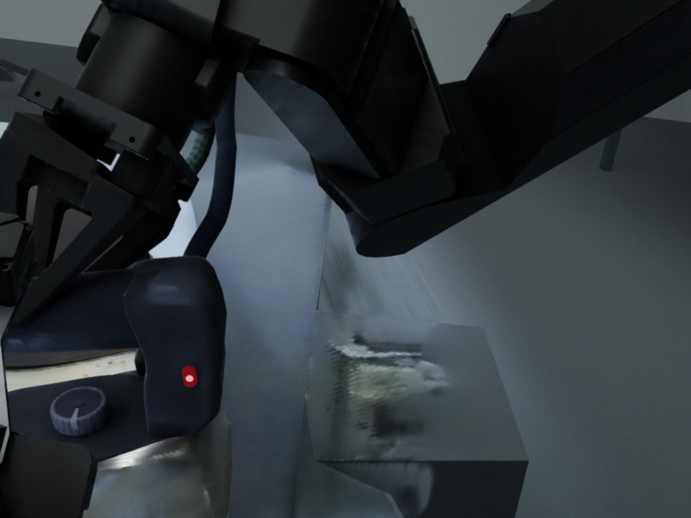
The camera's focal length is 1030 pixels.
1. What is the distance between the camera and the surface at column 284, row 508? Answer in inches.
~42.6 inches.
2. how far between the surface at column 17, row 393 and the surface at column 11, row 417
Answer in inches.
~0.8 inches.
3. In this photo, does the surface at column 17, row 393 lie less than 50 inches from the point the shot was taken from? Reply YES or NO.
YES.
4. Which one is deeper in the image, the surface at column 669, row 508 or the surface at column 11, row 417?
The surface at column 669, row 508.
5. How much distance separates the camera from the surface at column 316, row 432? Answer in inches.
~50.1 inches.
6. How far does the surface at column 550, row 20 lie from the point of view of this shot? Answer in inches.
~23.5 inches.
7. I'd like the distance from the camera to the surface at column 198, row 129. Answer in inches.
~20.1 inches.
